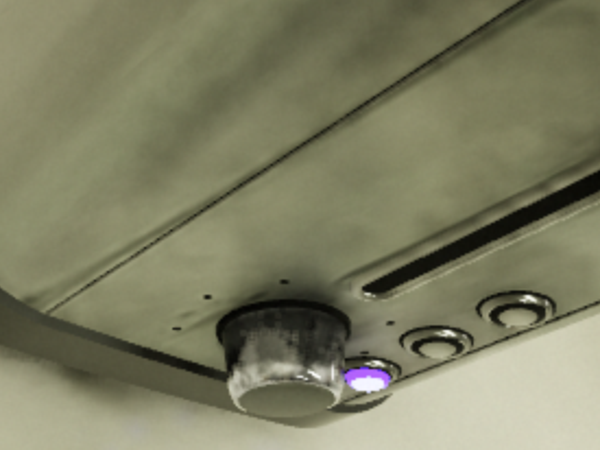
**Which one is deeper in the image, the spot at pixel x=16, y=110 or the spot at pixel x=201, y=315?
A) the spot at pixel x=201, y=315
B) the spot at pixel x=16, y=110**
A

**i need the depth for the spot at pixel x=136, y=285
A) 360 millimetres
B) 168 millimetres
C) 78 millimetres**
B

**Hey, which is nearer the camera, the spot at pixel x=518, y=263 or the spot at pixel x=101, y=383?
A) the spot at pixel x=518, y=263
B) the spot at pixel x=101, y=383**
A

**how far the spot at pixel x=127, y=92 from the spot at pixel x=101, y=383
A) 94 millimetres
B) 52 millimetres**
A

